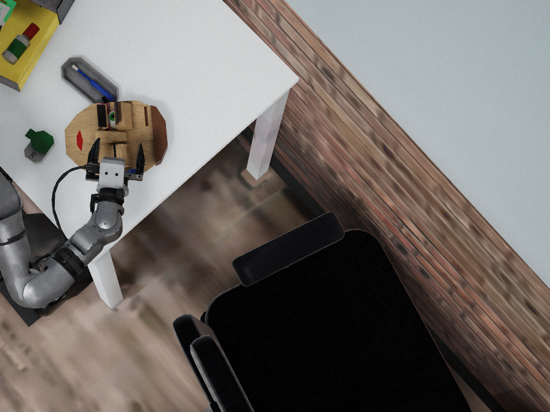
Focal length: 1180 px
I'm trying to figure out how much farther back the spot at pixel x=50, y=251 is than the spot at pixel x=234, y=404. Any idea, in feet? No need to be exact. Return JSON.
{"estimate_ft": 2}
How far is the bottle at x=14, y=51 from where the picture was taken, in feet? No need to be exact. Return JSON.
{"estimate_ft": 8}
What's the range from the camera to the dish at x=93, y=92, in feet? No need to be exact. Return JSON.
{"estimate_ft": 8}
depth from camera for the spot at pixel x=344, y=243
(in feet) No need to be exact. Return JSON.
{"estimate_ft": 9}
